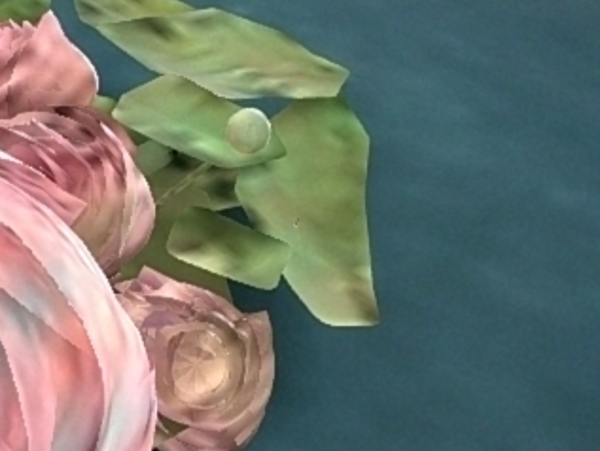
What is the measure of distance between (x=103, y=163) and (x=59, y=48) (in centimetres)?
2.5

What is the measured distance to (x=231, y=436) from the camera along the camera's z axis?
22.6 centimetres

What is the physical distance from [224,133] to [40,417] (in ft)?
0.246

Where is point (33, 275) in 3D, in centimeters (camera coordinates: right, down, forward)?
(-3.6, 0.7, 17.5)

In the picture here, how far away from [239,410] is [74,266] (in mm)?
59

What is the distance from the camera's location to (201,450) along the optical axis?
0.224 metres

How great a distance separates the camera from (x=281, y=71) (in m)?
0.262

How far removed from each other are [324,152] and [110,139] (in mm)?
54

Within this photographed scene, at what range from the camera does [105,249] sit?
0.215 meters

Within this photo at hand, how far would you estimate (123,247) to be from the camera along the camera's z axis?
0.214 metres

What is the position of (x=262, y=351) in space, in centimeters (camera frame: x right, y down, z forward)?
(-0.7, 2.2, 23.1)

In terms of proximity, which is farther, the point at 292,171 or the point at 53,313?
the point at 292,171

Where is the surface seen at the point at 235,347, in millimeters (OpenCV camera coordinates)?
(-11, 21, 223)

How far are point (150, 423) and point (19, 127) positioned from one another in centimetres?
5.8

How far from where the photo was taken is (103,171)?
0.212 meters

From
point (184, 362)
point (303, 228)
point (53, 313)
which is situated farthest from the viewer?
point (303, 228)

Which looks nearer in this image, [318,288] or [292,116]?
[318,288]

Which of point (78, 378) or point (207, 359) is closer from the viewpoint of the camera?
point (78, 378)

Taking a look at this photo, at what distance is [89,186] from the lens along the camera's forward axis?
8.22 inches

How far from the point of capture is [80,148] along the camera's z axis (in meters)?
0.213

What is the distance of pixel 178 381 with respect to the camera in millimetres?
219

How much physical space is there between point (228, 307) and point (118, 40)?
0.060 metres

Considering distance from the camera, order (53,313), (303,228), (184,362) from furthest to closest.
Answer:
(303,228) → (184,362) → (53,313)
